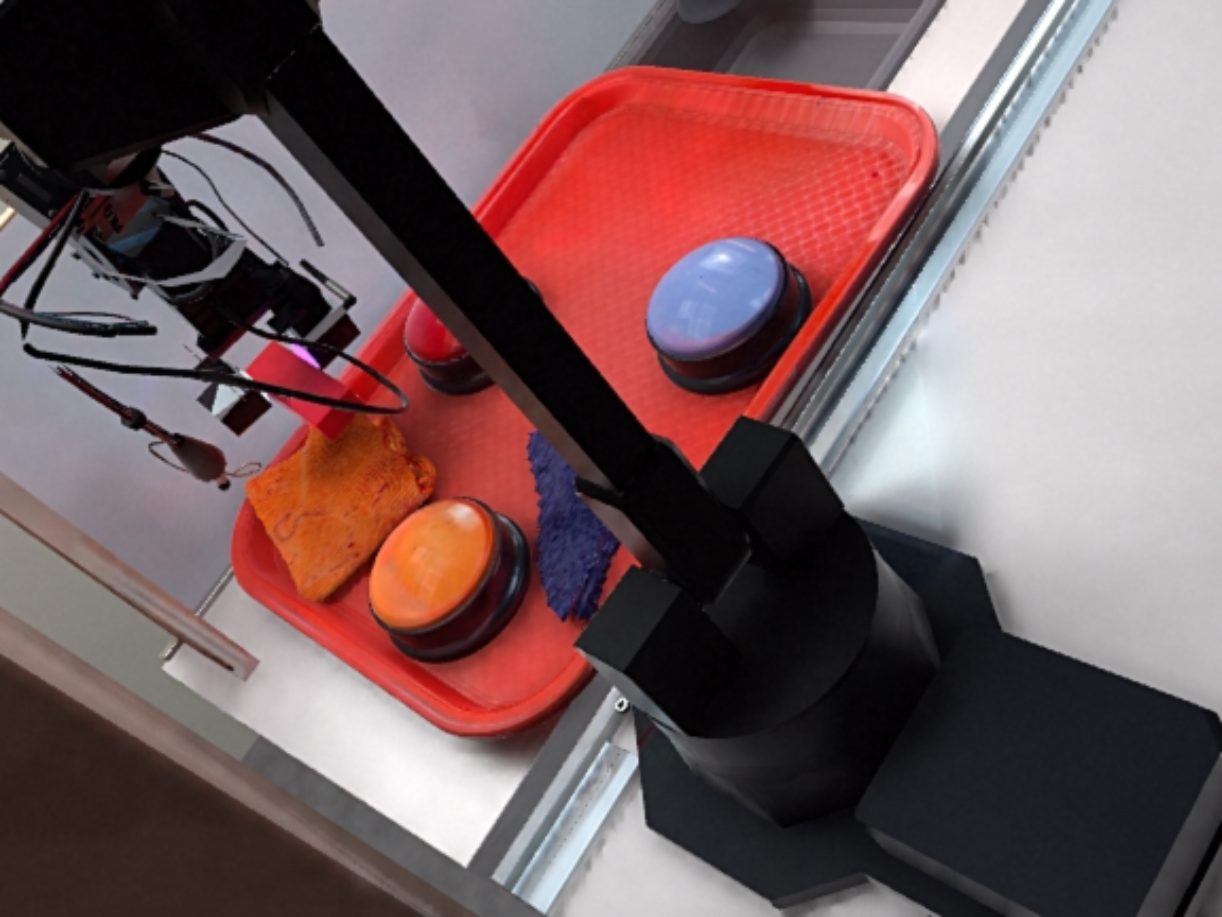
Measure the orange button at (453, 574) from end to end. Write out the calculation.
Actual size ≈ 8.1 cm
Endpoints: (390, 638), (511, 518)
Apparent size = √((511 − 390)² + (638 − 518)²) = 170 px
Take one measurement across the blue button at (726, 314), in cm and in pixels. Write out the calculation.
Actual size ≈ 8.0 cm
Endpoints: (666, 375), (784, 257)
Apparent size = √((784 − 666)² + (375 − 257)²) = 167 px
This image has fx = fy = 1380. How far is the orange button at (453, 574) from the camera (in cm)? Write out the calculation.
Distance from the camera = focal length × actual size / apparent size = 1380 × 8.1 / 170 = 65.8 cm
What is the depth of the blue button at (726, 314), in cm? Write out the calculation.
Distance from the camera = focal length × actual size / apparent size = 1380 × 8.0 / 167 = 66.1 cm
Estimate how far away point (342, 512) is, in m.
0.718
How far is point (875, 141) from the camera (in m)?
0.702
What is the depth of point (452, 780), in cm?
61.5
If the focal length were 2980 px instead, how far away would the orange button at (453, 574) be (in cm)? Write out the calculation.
Distance from the camera = focal length × actual size / apparent size = 2980 × 8.1 / 170 = 142.0 cm
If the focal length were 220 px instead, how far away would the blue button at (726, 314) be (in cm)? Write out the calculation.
Distance from the camera = focal length × actual size / apparent size = 220 × 8.0 / 167 = 10.5 cm
